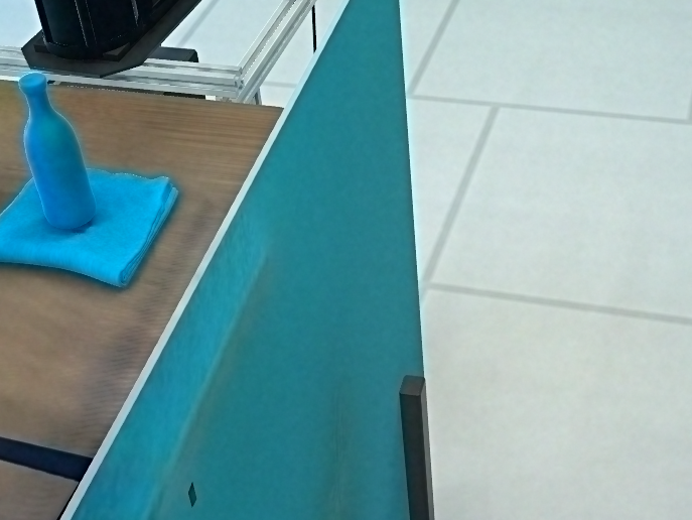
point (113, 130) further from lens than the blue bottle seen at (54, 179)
Yep.

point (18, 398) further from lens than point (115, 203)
Nope.

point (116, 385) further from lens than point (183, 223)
Nope.

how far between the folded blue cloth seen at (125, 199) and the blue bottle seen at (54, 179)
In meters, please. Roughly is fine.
It's about 0.07m.

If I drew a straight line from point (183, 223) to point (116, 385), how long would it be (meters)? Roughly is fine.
That's roughly 0.15m.

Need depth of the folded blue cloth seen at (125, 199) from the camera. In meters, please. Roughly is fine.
Close to 0.86m.

